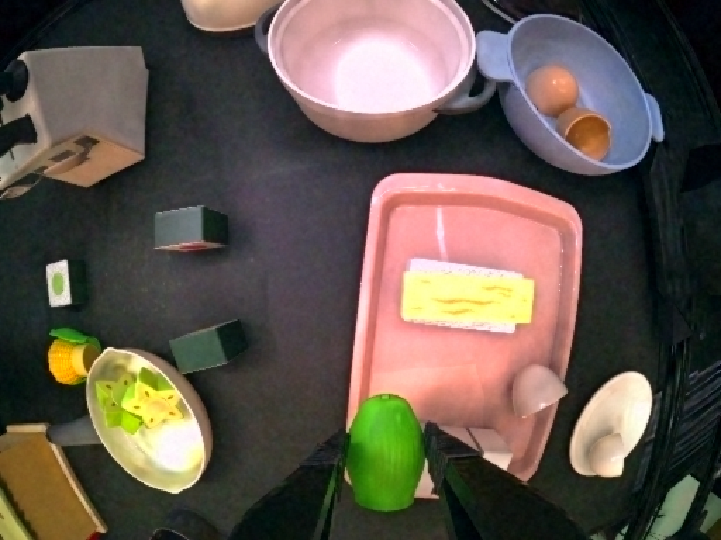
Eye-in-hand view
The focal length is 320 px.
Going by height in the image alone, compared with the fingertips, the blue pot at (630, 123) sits higher.
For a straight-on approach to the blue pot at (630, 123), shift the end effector 19.1 centimeters to the right and 15.1 centimeters up.
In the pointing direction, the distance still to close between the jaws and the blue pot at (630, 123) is 10.0 centimeters.
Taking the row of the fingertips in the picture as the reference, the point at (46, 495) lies below it.
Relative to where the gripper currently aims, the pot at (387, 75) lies 0.9 centimeters to the right and 16.4 centimeters up.
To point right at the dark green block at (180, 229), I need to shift 11.4 centimeters to the left and 6.8 centimeters up.
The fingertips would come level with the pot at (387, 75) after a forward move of 14.2 centimeters.
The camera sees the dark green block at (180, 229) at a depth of 16.5 centimeters.
